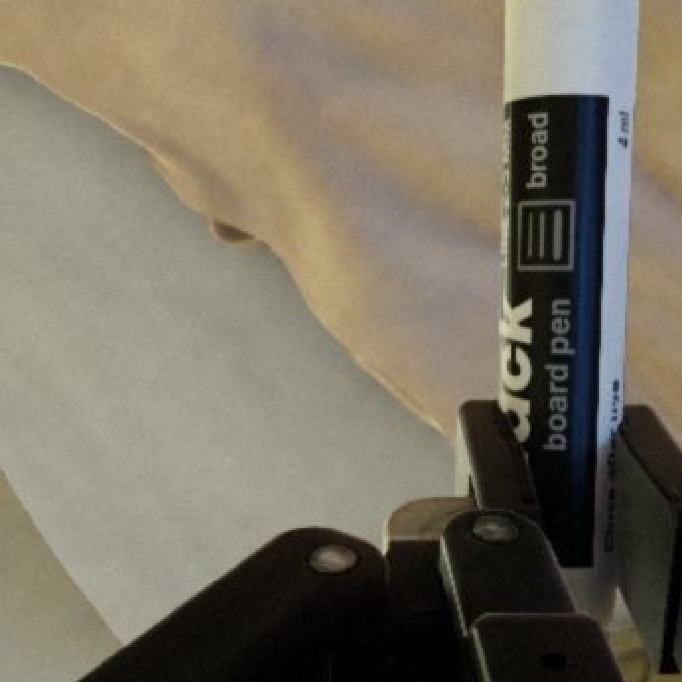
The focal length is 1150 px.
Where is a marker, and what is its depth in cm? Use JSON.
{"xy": [543, 353], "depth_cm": 15.6}
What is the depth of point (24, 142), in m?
0.331
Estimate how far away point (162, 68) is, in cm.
25.9
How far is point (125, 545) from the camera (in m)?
0.513
